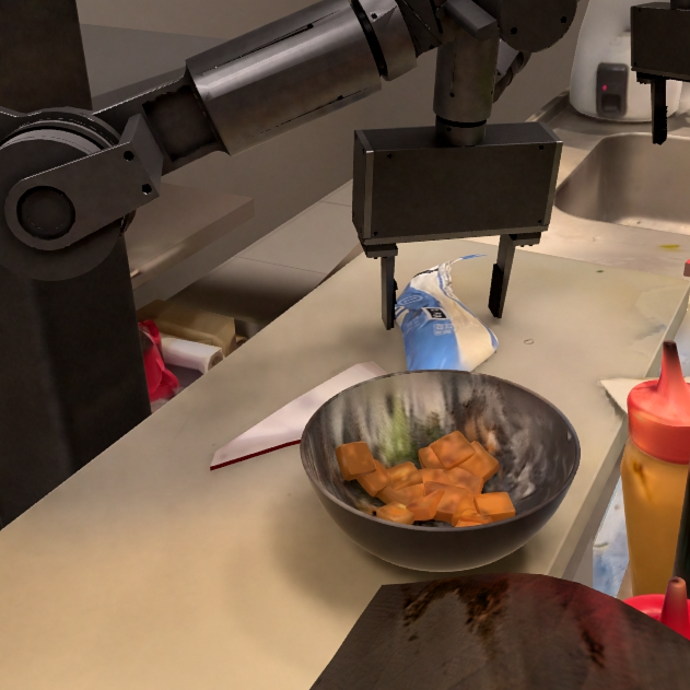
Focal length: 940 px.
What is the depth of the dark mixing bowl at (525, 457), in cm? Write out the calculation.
Real size: about 16.7 cm
Edges: (305, 470), (577, 470)
Size in pixels = 577 - 305 = 272 px
Depth = focal length * real size / size in pixels = 940 * 16.7 / 272 = 57.7 cm
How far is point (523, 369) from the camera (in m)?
0.798
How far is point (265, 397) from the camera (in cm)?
75.3
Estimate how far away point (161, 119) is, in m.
0.626
